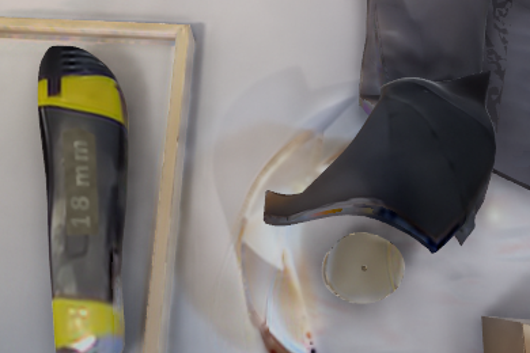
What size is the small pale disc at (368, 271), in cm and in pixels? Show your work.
Actual span: about 3.4 cm
Edges: (327, 251), (397, 286)
Apparent span = sqrt((397 - 327)^2 + (286 - 251)^2) = 78 px
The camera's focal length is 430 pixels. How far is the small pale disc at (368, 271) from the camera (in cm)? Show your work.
Distance = focal length * actual span / apparent span = 430 * 3.4 / 78 = 18.7 cm
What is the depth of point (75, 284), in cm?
17.5
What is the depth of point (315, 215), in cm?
14.1
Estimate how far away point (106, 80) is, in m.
0.207
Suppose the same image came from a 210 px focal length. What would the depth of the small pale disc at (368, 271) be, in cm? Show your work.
Distance = focal length * actual span / apparent span = 210 * 3.4 / 78 = 9.2 cm
